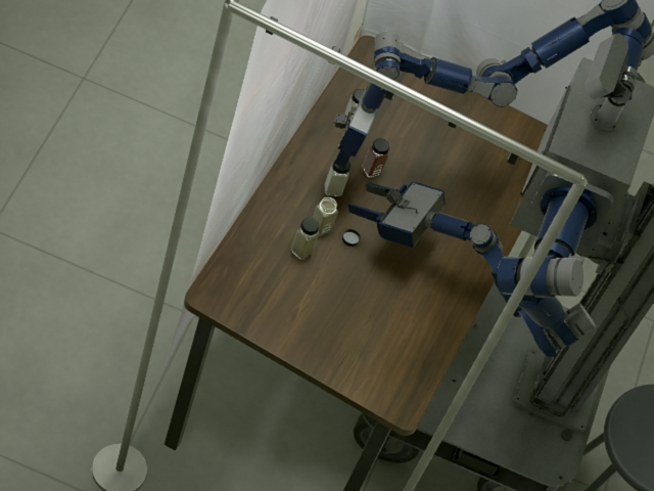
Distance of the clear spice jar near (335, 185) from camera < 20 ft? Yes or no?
Yes.
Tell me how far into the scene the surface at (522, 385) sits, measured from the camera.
Around 13.8 ft.
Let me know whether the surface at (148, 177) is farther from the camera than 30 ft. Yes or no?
No.
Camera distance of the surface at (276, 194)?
Around 12.9 ft.
